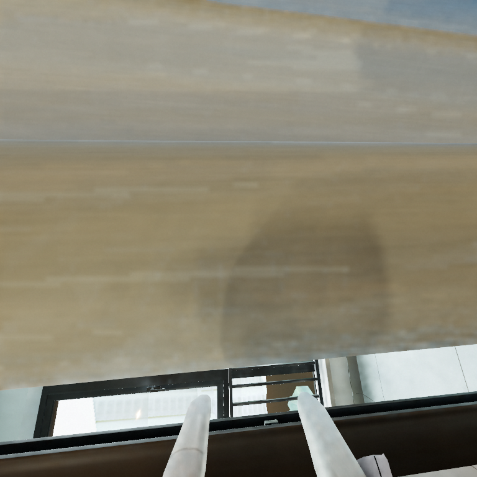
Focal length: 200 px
The straight-line distance between the gripper tips and point (146, 431) is 32.7 centimetres.
In the camera picture, the jaws need to travel toward point (263, 38) by going up.
Counting only the direction the gripper points, point (263, 38) is ahead of the jaw tips by 8.4 centimetres.
Distance from the claw tips to point (251, 27) is estimated at 21.4 centimetres.
To be in line with point (263, 38), the fingertips should slide 0.9 centimetres right.
